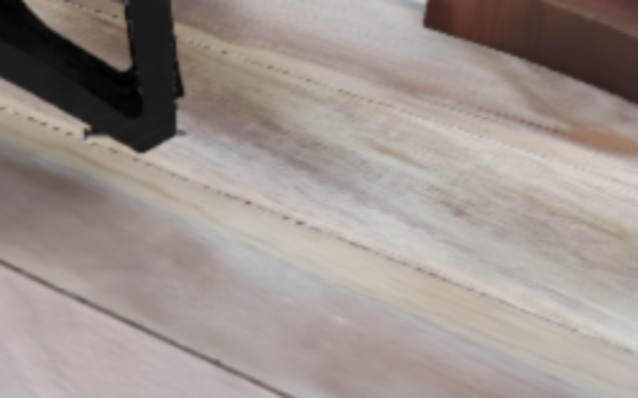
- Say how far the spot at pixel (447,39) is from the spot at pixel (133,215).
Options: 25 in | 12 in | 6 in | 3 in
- 6 in
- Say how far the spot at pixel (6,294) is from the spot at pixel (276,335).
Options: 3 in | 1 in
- 3 in
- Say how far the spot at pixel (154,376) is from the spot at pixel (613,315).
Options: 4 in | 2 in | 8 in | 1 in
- 4 in
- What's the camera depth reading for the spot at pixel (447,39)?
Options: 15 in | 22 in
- 15 in
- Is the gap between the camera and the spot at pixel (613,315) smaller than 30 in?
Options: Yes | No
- Yes
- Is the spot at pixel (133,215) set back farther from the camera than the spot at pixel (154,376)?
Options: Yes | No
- Yes
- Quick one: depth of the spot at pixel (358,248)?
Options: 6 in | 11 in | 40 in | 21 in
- 11 in
